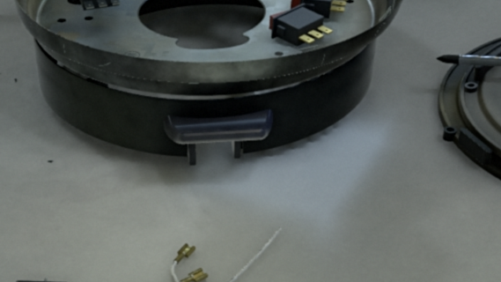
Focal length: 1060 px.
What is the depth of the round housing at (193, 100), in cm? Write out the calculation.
Real size ~ 19.0 cm
Edge pixels: (45, 100), (360, 102)
Apparent size = sqrt((360 - 45)**2 + (102 - 100)**2) = 315 px
Distance = focal length * real size / apparent size = 1060 * 19.0 / 315 = 63.9 cm
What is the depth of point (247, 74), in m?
0.564
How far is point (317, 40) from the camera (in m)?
0.631
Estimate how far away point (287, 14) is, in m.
0.628
